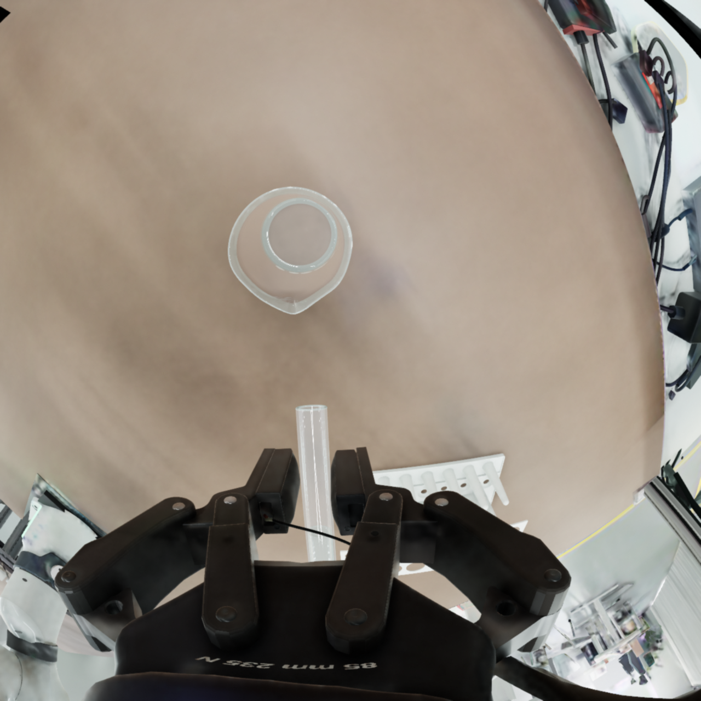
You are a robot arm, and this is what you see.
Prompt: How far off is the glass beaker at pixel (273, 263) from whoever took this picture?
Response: 0.294 metres

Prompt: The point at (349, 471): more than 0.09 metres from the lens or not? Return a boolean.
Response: true

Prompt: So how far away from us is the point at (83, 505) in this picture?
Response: 0.425 metres

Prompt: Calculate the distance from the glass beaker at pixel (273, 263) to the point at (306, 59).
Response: 0.190 metres

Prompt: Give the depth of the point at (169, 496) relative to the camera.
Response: 0.415 metres

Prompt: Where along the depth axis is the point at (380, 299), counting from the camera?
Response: 0.324 metres

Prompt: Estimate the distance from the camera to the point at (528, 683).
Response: 0.035 metres

